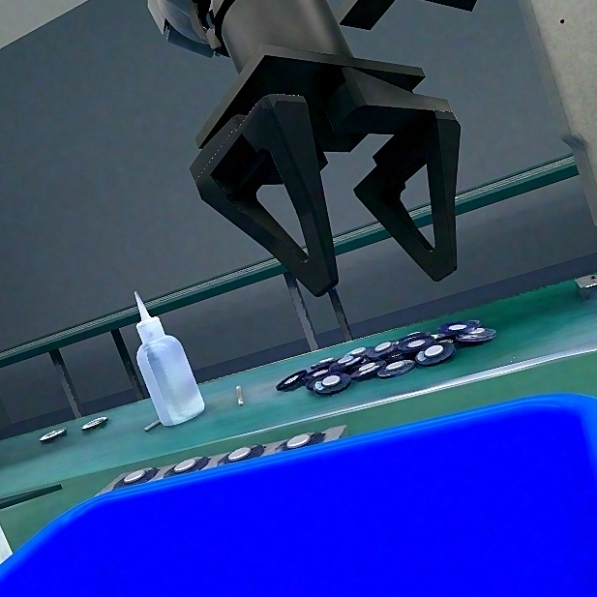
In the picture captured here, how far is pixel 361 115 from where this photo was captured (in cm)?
30.4

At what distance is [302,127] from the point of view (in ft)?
0.874

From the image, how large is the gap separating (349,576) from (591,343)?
1.257ft

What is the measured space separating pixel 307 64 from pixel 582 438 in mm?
199

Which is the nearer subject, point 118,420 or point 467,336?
point 467,336

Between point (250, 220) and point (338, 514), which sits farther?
point (250, 220)

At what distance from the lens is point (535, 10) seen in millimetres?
732

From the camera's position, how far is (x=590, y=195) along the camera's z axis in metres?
0.835

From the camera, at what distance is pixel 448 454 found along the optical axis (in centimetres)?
17.7

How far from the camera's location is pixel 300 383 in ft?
2.318

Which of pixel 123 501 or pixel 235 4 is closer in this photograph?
pixel 123 501

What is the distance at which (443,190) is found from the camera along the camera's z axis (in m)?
0.325

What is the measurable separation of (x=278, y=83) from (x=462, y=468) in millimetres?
191

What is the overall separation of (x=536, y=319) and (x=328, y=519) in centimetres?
48.9

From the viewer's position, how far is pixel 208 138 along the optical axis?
0.316m

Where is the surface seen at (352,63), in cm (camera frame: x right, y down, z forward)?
(2.5, -10.8, 30.6)

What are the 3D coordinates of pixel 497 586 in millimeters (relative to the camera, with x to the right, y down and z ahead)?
(53, 77, 178)
